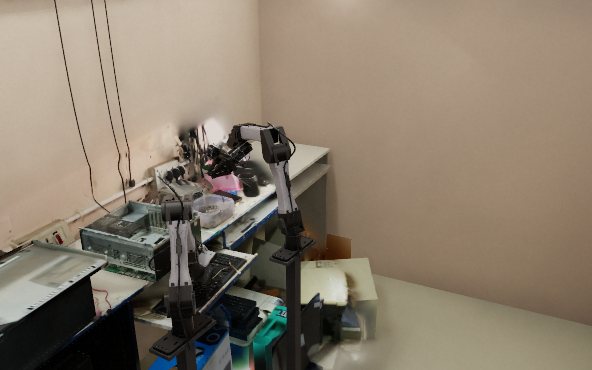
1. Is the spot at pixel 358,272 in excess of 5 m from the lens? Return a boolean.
False
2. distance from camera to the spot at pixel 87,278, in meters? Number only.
1.71
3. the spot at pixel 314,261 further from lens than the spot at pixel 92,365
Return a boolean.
True
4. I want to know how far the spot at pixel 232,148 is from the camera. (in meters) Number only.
2.37
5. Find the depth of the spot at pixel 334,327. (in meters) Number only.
2.90
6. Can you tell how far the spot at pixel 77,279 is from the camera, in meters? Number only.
1.68
